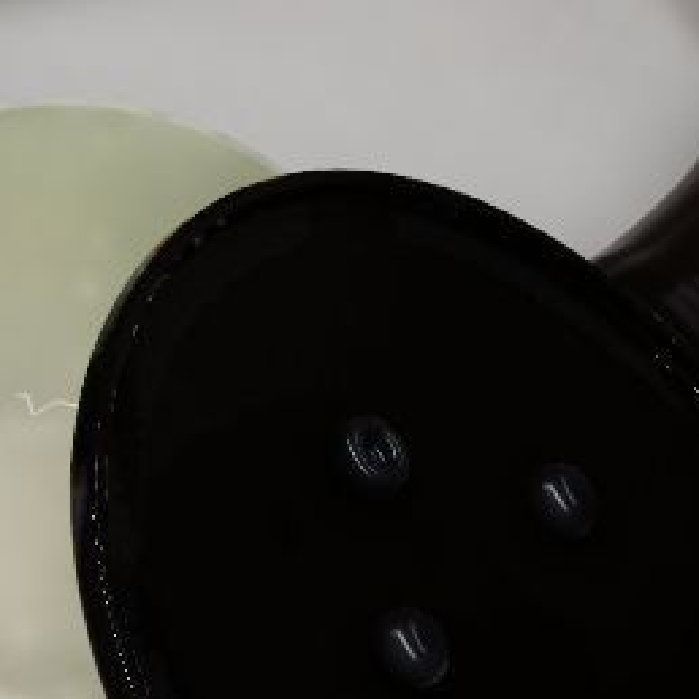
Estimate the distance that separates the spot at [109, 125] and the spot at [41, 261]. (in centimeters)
2.2 cm
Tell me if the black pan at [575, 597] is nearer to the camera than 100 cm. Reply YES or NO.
YES
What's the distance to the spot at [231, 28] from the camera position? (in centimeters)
54.6 cm
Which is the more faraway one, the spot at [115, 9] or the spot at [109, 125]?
the spot at [115, 9]
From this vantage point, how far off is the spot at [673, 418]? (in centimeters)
47.9 cm
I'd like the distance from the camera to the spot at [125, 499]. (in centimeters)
41.0 cm
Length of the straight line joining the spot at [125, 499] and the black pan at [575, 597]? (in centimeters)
6.9 cm
